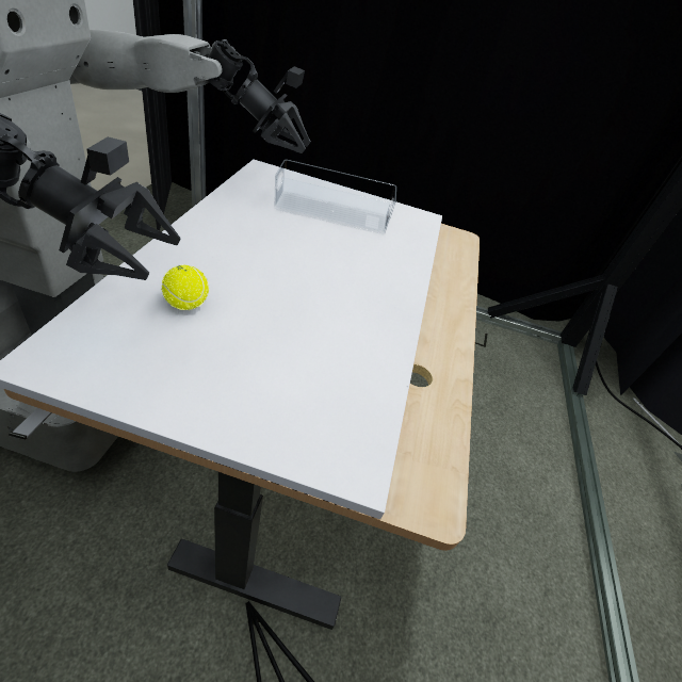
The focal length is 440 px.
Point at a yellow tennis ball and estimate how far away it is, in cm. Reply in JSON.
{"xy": [180, 281], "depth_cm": 61.8}
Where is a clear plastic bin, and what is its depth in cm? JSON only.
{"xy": [339, 205], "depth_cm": 91.7}
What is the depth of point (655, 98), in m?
1.435
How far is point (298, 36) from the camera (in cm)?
173.2
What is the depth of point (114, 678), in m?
0.857
